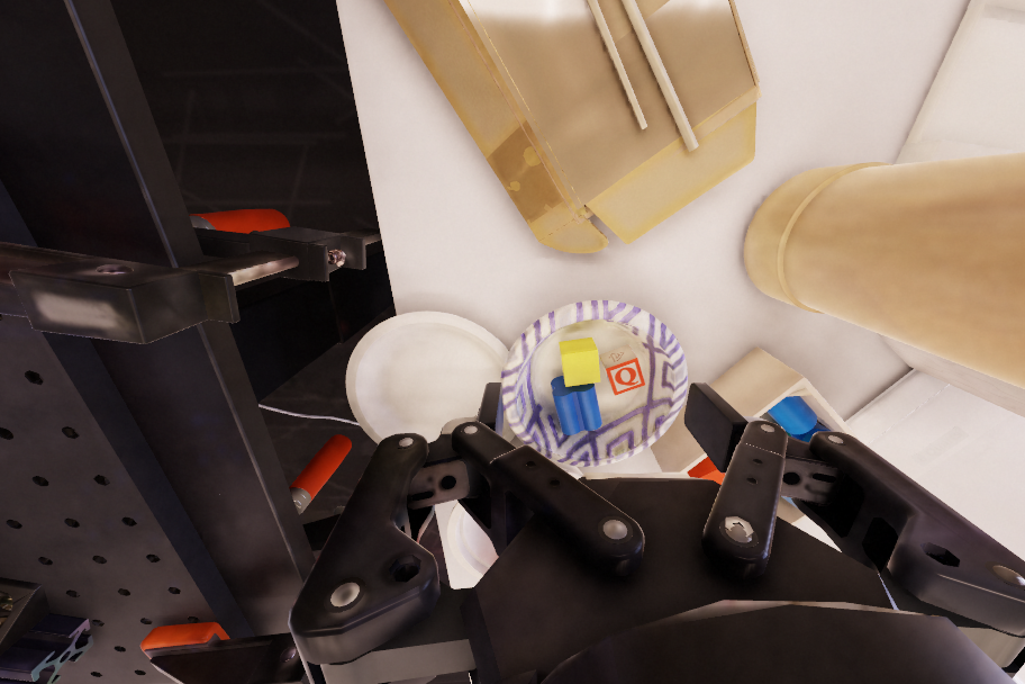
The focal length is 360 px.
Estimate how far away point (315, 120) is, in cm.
85.3
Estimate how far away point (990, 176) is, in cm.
14.4
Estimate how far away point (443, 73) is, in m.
0.206
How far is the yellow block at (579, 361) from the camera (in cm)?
30.6
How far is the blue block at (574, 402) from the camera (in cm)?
30.1
